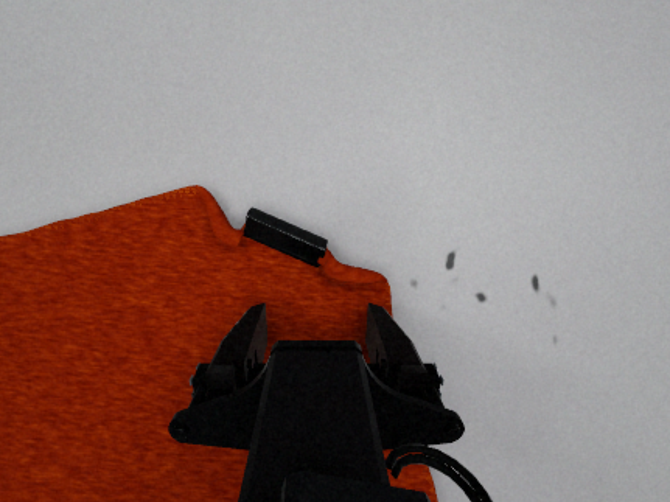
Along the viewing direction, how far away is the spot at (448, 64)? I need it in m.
approx. 0.185 m
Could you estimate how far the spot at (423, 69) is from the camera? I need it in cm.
approx. 18.3 cm
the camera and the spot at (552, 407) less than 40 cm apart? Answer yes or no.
yes
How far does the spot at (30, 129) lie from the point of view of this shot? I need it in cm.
approx. 16.4 cm
